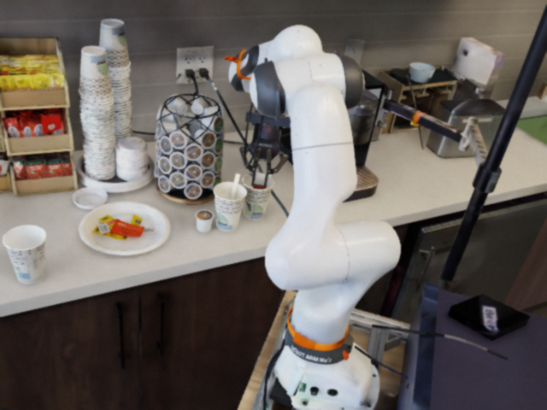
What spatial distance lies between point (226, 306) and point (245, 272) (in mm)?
126

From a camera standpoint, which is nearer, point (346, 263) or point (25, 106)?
point (346, 263)

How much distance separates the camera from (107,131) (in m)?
1.533

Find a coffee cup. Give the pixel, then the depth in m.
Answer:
(27, 272), 1.248 m

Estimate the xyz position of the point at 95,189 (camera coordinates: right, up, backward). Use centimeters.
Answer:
(-50.6, 4.5, -158.7)

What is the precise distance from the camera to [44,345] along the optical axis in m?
1.360

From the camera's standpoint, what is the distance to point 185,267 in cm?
140.7

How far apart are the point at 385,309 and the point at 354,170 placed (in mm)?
1138

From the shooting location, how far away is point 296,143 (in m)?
0.973

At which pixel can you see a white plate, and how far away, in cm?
(143, 212), 153.0 cm

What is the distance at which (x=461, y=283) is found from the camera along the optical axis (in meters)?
2.023

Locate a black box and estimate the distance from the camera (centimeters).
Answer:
[491, 327], 113.8 centimeters

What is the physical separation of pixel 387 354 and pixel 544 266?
138.7 centimetres

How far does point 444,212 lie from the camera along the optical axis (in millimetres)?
1794

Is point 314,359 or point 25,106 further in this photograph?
point 25,106

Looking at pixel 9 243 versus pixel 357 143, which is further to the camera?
pixel 357 143

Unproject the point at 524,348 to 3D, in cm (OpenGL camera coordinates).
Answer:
(51.1, -29.3, -113.8)

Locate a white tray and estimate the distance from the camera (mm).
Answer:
(129,186), 1597 mm

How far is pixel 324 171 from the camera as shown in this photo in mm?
947

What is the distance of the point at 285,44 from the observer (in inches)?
42.84

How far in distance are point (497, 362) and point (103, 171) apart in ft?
3.686

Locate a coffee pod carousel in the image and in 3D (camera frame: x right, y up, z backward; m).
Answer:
(214, 114), at (-0.158, 0.243, -1.492)
